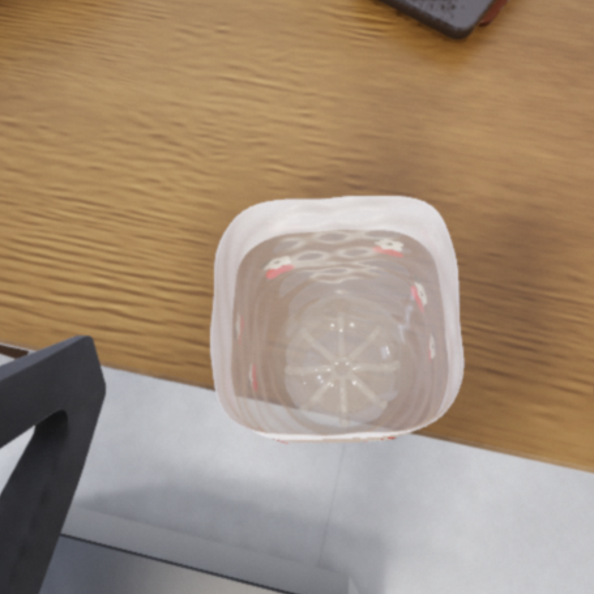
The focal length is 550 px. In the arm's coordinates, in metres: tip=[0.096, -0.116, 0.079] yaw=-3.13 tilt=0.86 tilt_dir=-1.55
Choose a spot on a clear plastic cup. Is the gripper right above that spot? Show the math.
Clear plastic cup: at (293, 295)
Spot straight below the gripper: (351, 418)
Error right in the image: about -0.023 m
Error up in the image: about 0.045 m
Image right, in the arm's axes = (cos(yaw), sin(yaw)) = (cos(-3.13), sin(-3.13)) = (-1.000, -0.012)
Image up, in the arm's axes = (-sin(yaw), cos(yaw)) = (0.012, -1.000)
Move = error right * image right + error up * image up = -0.023 * (-1.000, -0.012) + 0.045 * (0.012, -1.000) = (0.024, -0.045) m
New position = tip + move = (0.096, -0.116) + (0.024, -0.045) = (0.120, -0.161) m
Length of the move = sqrt(0.024^2 + (-0.045)^2) = 0.051 m
Lined up (within 0.02 m)? 0.051 >= 0.02, so no
